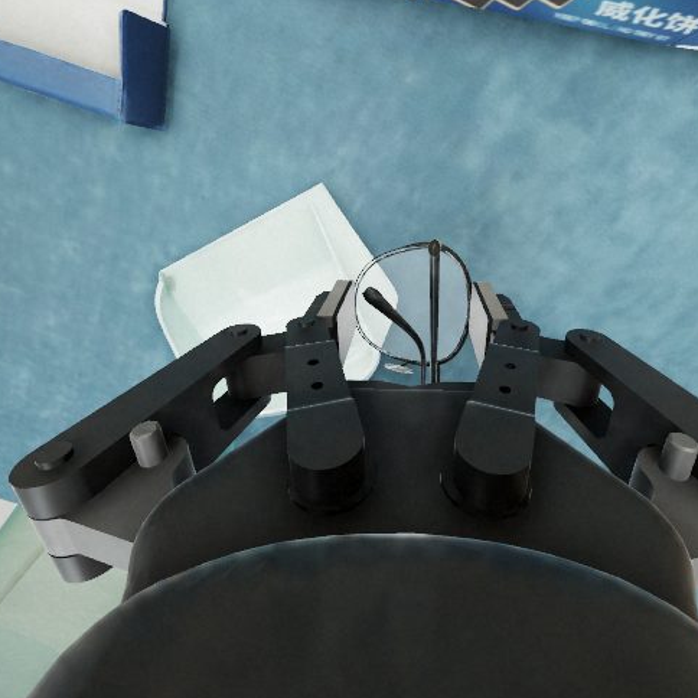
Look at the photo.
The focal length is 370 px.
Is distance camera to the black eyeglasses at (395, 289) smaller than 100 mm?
no
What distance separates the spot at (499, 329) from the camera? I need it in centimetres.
10 cm
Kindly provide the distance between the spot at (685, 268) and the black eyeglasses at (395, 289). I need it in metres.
0.22 m
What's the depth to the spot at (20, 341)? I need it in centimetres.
32 cm
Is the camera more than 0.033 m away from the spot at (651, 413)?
yes
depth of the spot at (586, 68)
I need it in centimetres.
17 cm
